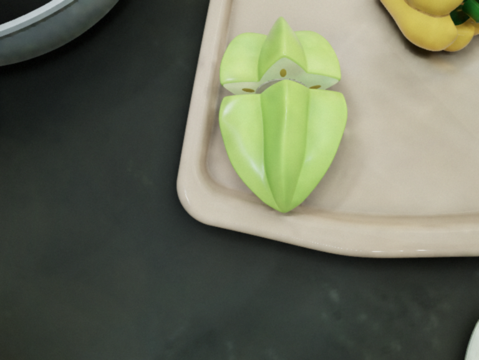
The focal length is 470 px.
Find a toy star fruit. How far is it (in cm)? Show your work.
Position in the image: (259, 138)
Endpoints: (273, 84), (306, 198)
Span in the image = sqrt((306 - 273)**2 + (198 - 84)**2) = 119 px
Actual span ~ 4.5 cm
Distance from the camera = focal length * actual span / span in the image = 470 * 4.5 / 119 = 17.8 cm
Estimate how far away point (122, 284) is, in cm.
19.8
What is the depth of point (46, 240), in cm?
20.9
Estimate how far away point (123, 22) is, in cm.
25.3
